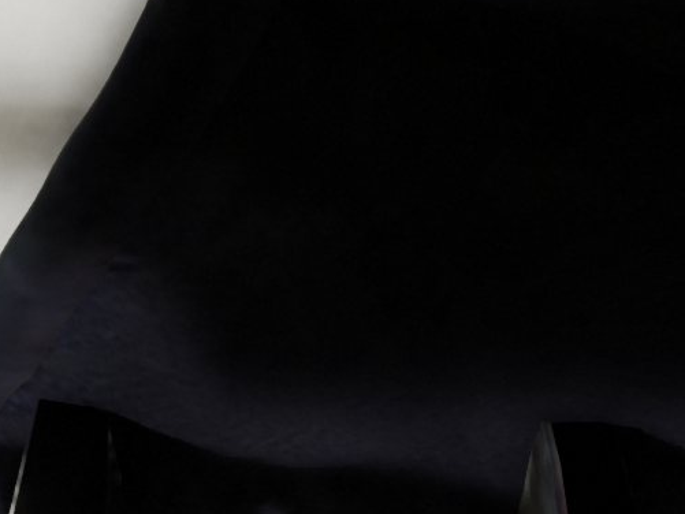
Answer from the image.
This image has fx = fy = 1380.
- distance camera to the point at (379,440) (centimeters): 13.6
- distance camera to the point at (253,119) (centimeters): 10.0
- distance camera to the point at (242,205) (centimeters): 10.8
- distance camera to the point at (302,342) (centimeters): 12.2
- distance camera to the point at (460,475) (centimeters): 14.2
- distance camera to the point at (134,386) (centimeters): 13.0
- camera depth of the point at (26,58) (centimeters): 11.3
